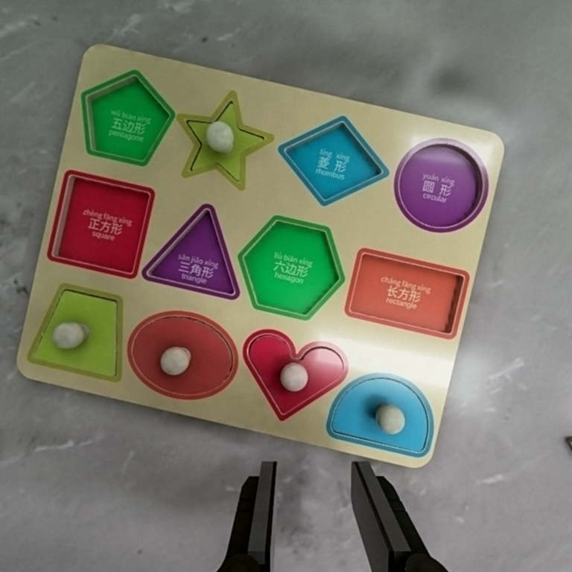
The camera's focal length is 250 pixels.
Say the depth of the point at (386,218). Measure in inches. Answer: 5.0
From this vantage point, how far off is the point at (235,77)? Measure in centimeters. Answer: 12.7
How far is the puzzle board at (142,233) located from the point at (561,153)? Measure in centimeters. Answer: 22.9
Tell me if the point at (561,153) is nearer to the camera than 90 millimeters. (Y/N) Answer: N
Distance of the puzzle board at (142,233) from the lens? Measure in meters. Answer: 0.128
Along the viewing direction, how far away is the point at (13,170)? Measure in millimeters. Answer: 135
